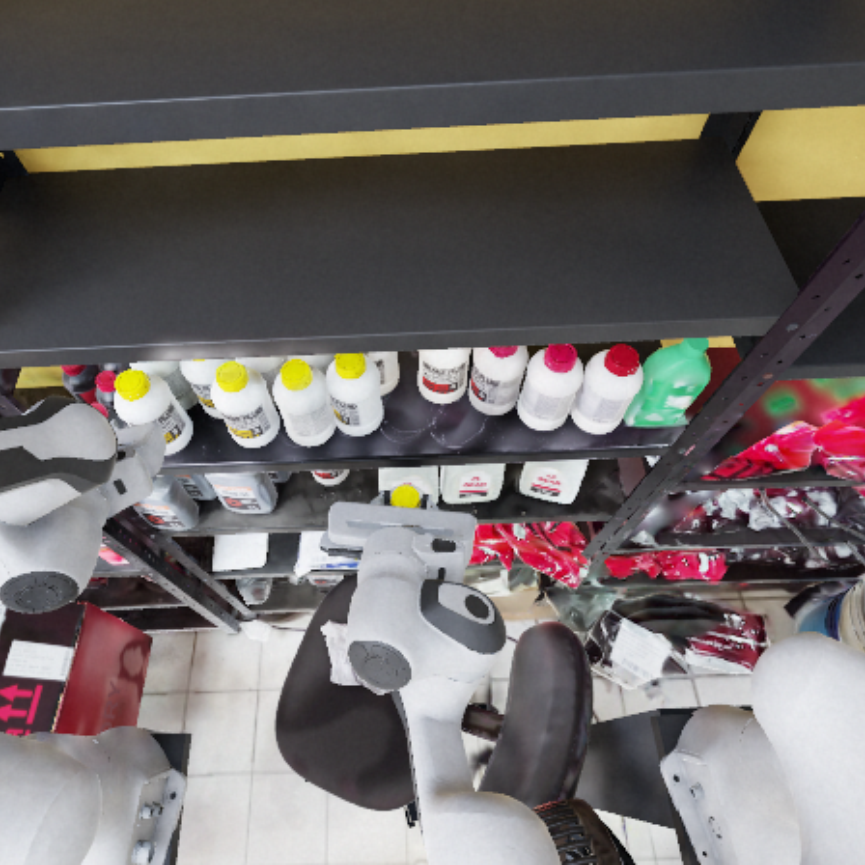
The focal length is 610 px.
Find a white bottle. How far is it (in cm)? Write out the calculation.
Pixel: (533, 410)
Edge pixels: (523, 383), (573, 398)
Apparent span = √((573 - 523)² + (398 - 383)²) = 52 px
Real span ≈ 7.3 cm
Distance = focal length · real span / apparent span = 610 · 7.3 / 52 = 85.6 cm
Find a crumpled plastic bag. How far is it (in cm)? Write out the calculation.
Pixel: (736, 510)
Edge pixels: (685, 517), (758, 507)
Apparent span = √((758 - 685)² + (517 - 507)²) = 74 px
Real span ≈ 16.6 cm
Distance = focal length · real span / apparent span = 610 · 16.6 / 74 = 136.8 cm
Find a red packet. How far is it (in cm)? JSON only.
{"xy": [779, 458], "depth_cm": 106.5}
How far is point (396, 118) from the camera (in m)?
0.43
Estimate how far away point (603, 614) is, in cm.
179.2
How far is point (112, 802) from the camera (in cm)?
67.4
